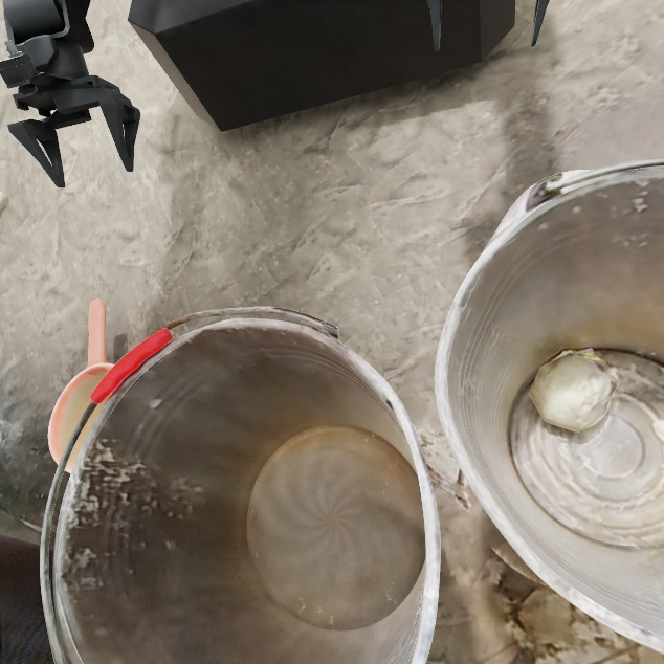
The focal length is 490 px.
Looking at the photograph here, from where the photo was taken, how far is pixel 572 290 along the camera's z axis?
0.506 m

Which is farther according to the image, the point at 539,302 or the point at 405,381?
the point at 405,381

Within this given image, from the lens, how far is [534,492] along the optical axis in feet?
1.883

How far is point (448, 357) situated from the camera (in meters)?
0.370

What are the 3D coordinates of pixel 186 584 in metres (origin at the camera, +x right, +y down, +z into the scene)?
(-0.153, 0.266, 0.510)

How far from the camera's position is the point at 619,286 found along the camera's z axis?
1.624 ft

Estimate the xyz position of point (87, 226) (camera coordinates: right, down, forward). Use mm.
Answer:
(-514, -221, 1020)

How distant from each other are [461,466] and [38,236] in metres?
1.071

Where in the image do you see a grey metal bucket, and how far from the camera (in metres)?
(315,559), 0.594 metres

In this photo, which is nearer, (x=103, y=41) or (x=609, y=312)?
(x=609, y=312)

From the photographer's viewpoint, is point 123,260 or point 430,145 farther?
point 123,260

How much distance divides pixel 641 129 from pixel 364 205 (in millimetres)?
422

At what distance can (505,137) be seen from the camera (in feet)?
2.578

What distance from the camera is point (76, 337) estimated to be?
0.913 meters

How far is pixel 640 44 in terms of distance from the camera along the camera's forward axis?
77.3cm

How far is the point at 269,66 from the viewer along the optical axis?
2.646 feet

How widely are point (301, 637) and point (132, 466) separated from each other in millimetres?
266

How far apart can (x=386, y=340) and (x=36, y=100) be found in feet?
1.753
